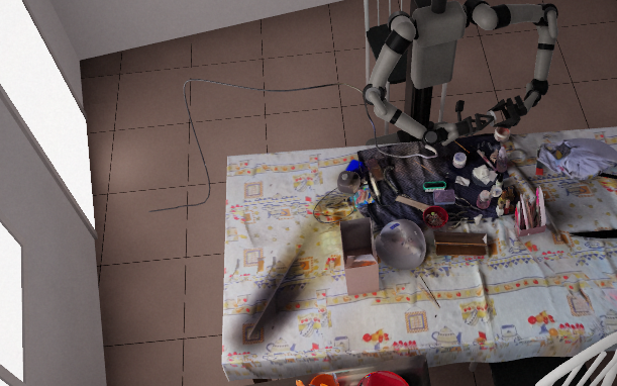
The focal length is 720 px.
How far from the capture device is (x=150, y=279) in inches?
144.99

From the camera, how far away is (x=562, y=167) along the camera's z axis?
2935 millimetres

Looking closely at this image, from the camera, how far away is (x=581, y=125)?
4001mm

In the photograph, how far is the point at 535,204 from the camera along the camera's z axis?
8.924ft

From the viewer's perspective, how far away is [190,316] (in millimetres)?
3551

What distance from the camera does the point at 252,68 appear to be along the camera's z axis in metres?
4.433

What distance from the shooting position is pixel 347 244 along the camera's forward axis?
9.116 feet

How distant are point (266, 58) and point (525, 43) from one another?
1.591 meters

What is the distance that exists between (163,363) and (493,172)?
69.95 inches

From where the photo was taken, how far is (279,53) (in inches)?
176.63

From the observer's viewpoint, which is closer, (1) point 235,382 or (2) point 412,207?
(2) point 412,207

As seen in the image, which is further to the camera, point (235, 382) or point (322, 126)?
point (322, 126)

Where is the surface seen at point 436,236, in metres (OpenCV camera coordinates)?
(0.506, 0.173, 2.828)

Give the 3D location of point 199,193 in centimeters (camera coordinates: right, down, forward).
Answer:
(-60.1, 0.3, 395.1)

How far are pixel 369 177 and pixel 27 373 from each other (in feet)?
4.901

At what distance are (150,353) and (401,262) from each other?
142.7cm

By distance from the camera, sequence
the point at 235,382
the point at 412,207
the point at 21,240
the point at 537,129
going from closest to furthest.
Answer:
the point at 21,240 < the point at 412,207 < the point at 235,382 < the point at 537,129
